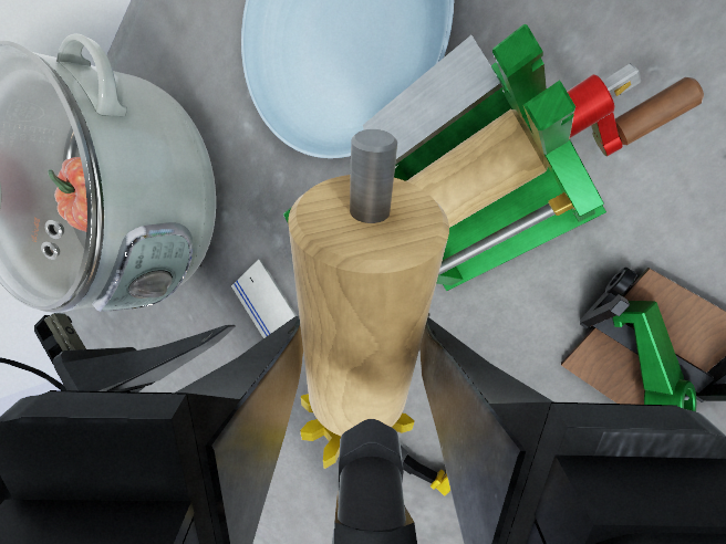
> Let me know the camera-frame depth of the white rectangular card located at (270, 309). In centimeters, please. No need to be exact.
42 centimeters
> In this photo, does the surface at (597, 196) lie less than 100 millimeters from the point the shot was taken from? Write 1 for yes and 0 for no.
0
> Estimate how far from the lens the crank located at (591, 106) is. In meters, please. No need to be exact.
0.19 meters
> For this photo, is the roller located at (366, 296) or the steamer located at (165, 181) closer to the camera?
the roller
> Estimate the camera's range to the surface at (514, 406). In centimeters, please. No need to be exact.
7 centimeters
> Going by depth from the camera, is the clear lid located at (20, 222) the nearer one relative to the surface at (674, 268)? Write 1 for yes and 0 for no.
0
